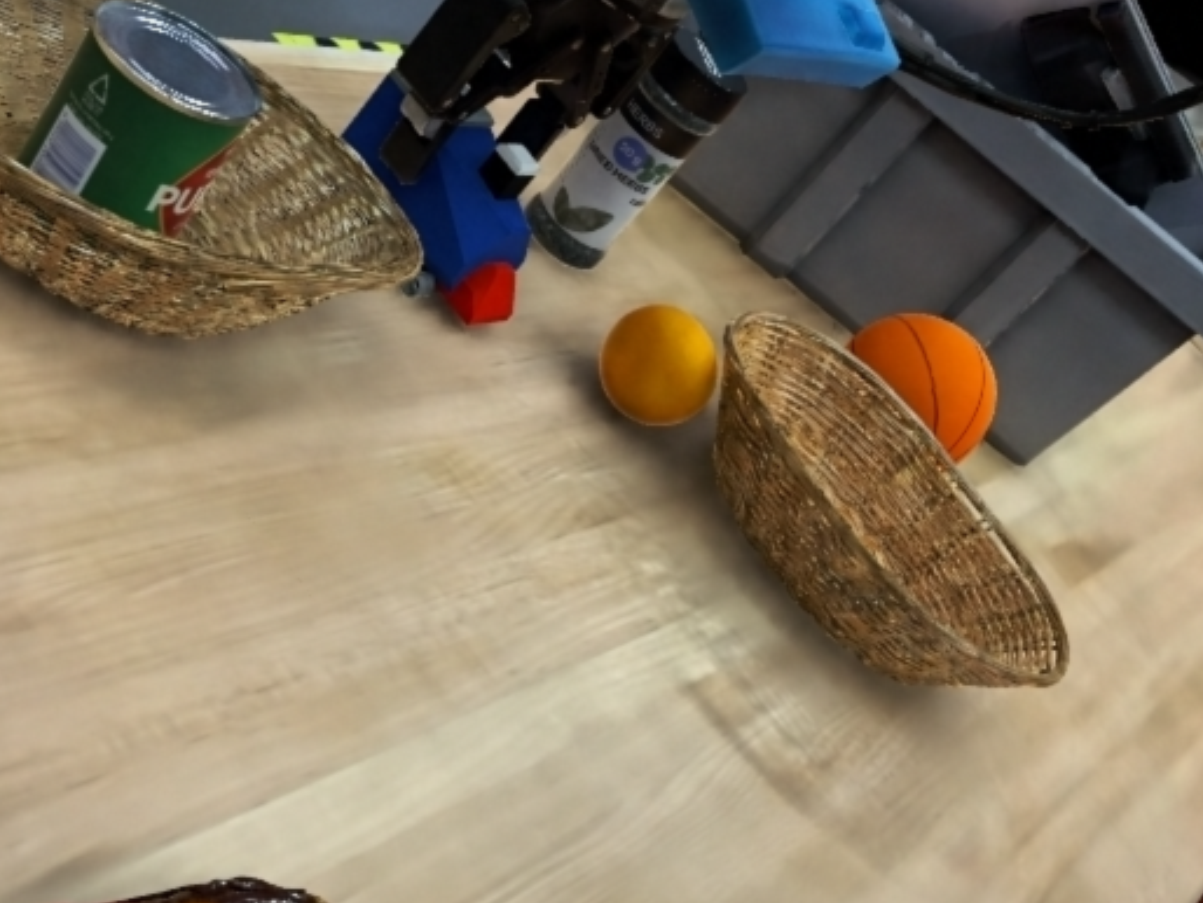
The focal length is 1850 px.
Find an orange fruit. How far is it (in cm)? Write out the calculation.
Position in the image: (651, 389)
Edge pixels: (615, 323), (701, 409)
Size in pixels = √((701 - 615)² + (409 - 323)²) = 122 px
Real size ≈ 5.6 cm
Depth = focal length × real size / size in pixels = 1850 × 5.6 / 122 = 84.9 cm
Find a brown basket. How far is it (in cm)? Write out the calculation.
Position in the image: (829, 543)
Edge pixels: (723, 340), (996, 687)
Size in pixels = √((996 - 723)² + (687 - 340)²) = 442 px
Real size ≈ 19.8 cm
Depth = focal length × real size / size in pixels = 1850 × 19.8 / 442 = 82.9 cm
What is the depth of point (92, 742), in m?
0.529
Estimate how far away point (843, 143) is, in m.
1.057
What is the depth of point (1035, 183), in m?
1.034
